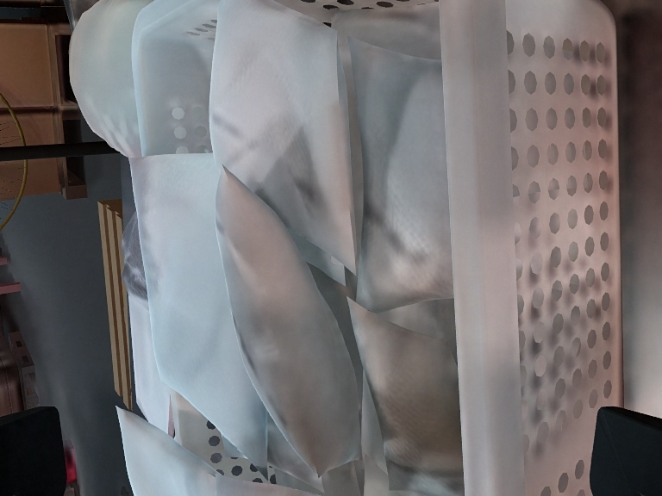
**Question:** Give the depth of the white plastic basket at column 476, row 93 relative to the camera.
(A) 181 millimeters
(B) 372 millimeters
(C) 88 millimeters
**Answer:** A

**Question:** Give the depth of the white pouch at column 313, row 413 relative to the camera.
(A) 2075 millimeters
(B) 1041 millimeters
(C) 522 millimeters
(D) 262 millimeters
**Answer:** D

**Question:** Give the depth of the point at column 253, row 32 relative to the camera.
(A) 273 millimeters
(B) 504 millimeters
(C) 147 millimeters
(D) 932 millimeters
**Answer:** A

**Question:** Give the depth of the point at column 171, row 339 relative to the camera.
(A) 576 millimeters
(B) 370 millimeters
**Answer:** B

**Question:** Give the depth of the point at column 658, row 401 relative to the camera.
(A) 142 millimeters
(B) 73 millimeters
(C) 275 millimeters
**Answer:** C

**Question:** Give the depth of the point at column 564, row 97 relative to the camera.
(A) 73 millimeters
(B) 132 millimeters
(C) 429 millimeters
(D) 238 millimeters
**Answer:** D

**Question:** Report the depth value at the point at column 561, row 280.
(A) 243 millimeters
(B) 416 millimeters
(C) 1217 millimeters
(D) 711 millimeters
**Answer:** A

**Question:** distance from camera to the point at column 377, row 284?
(A) 420 millimeters
(B) 268 millimeters
**Answer:** B

